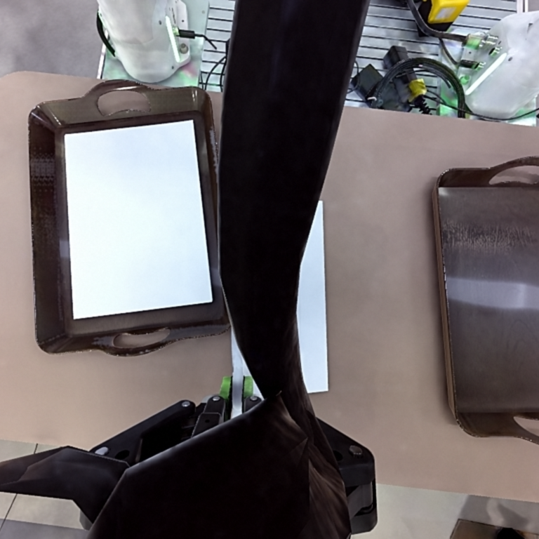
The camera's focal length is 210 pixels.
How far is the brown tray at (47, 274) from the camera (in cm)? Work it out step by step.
Actual span ≈ 41.9 cm
Edge pixels: (121, 79), (134, 356)
Apparent span = √((134 − 121)² + (356 − 79)²) = 277 px
Depth = focal length × actual span / apparent span = 210 × 41.9 / 277 = 31.8 cm
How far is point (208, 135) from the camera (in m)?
0.35
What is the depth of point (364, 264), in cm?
34.4
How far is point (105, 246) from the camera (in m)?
0.33
